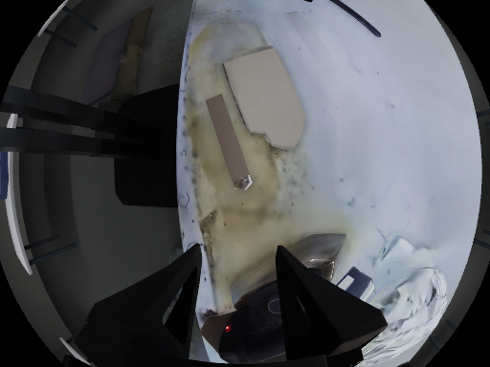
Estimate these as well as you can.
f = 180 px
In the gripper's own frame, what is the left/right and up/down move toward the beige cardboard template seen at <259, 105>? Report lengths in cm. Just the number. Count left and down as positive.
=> -2.4, -9.3
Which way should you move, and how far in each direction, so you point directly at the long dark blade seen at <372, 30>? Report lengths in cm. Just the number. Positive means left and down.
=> -24.4, -27.8
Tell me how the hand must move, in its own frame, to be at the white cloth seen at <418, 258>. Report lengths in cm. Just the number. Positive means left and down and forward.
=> -31.3, 11.2, 3.4
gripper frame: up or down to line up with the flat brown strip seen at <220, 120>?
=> up
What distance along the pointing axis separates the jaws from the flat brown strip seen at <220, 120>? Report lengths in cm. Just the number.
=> 15.7
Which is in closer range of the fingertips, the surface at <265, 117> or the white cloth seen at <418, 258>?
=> surface at <265, 117>
